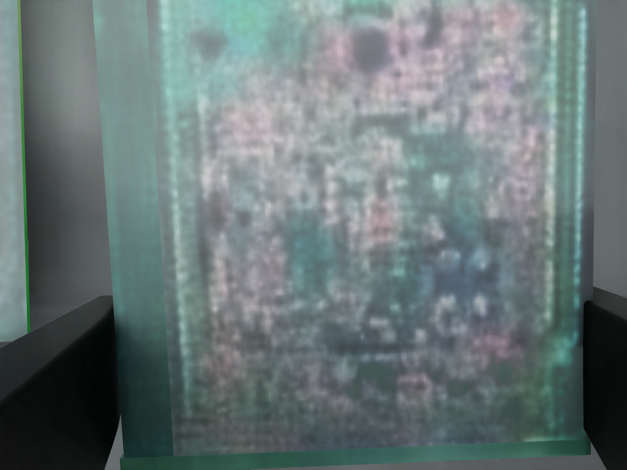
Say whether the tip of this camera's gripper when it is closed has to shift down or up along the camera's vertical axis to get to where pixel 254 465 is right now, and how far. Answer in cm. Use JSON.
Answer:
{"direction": "down", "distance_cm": 2.0}

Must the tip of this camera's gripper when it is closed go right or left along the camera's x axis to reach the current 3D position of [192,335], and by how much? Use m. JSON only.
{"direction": "left", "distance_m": 0.020}

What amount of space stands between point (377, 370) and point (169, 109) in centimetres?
4.8

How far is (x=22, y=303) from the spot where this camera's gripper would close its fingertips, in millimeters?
66

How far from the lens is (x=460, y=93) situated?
0.093m

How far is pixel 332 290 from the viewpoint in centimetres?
9.6

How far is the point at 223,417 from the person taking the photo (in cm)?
9.8

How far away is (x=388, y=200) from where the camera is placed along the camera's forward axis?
0.311 feet

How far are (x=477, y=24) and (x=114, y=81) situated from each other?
0.051 meters

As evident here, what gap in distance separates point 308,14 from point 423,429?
2.46 inches

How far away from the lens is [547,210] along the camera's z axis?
0.095 m

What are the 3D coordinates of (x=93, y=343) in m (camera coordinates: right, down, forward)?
(-0.029, 0.014, 0.089)

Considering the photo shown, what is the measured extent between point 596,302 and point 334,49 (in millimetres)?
52

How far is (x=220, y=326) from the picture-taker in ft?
0.316

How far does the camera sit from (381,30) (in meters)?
0.092

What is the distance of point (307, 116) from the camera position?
0.306 feet

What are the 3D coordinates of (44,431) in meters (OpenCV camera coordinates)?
(-0.031, 0.022, 0.075)

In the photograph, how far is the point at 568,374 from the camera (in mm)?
98

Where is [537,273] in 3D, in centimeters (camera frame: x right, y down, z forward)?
(3.3, 0.6, 9.6)

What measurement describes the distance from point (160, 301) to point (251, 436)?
2.4 cm

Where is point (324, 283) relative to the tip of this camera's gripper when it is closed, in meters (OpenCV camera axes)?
(-0.001, -0.007, -0.014)
